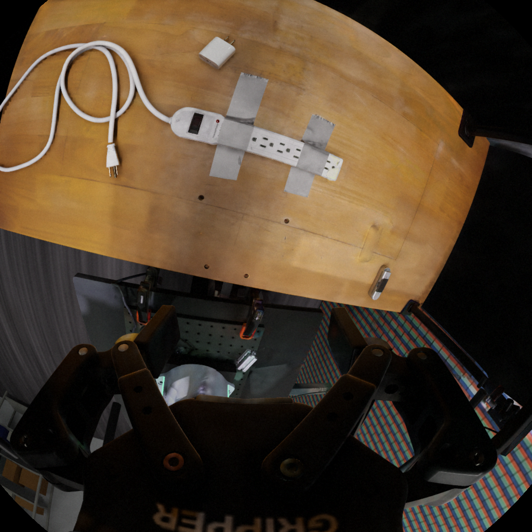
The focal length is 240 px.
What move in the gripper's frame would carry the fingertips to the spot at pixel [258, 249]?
left: 0.6 centimeters, down: 3.9 centimeters, forward: 31.0 centimeters
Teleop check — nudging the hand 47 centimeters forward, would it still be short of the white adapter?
no
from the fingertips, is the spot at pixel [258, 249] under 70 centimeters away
yes
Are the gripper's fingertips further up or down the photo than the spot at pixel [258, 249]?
down
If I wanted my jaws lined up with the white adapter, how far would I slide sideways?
left: 7.3 centimeters
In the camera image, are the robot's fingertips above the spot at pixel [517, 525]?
yes
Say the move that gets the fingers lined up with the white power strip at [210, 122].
left: 7.6 centimeters, up: 17.9 centimeters
